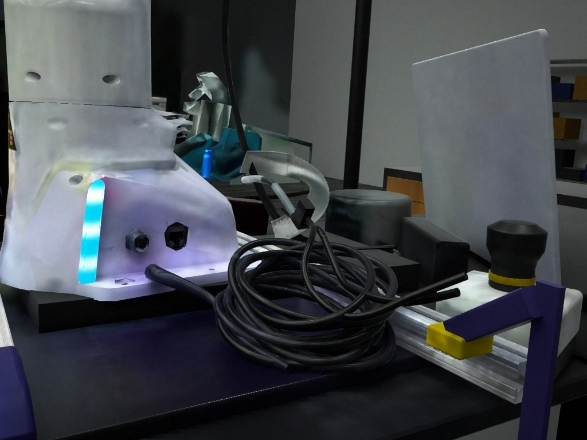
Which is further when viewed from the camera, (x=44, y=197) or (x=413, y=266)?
(x=413, y=266)

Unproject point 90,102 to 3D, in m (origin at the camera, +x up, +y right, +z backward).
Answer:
(0.087, -0.149, -0.440)

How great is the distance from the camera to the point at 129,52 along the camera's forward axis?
17.88 inches

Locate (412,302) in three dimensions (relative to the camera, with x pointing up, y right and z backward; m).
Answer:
(-0.048, 0.070, -0.349)

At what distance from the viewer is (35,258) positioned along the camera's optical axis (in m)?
0.45

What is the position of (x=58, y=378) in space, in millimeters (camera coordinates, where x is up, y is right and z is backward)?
(-93, -139, -352)

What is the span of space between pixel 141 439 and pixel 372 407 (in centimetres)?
13.4

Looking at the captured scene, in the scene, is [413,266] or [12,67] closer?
[12,67]

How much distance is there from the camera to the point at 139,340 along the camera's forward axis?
414 mm

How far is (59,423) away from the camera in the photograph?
30.2cm

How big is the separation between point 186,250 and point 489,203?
34.6 centimetres

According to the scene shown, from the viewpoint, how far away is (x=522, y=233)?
40.8 cm

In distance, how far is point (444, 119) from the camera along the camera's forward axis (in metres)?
0.76

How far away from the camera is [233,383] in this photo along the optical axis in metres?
0.35

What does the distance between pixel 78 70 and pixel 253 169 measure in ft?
0.66

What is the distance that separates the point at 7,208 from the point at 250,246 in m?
0.20

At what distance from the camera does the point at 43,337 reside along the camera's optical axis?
41.2 centimetres

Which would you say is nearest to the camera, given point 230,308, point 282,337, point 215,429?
point 215,429

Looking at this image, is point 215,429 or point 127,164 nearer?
point 215,429

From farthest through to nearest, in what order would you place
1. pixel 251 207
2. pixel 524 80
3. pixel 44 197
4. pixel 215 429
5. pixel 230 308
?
pixel 251 207 > pixel 524 80 > pixel 44 197 > pixel 230 308 > pixel 215 429

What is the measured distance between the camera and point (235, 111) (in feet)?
1.86

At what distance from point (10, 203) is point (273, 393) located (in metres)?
0.26

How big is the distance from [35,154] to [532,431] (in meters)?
0.38
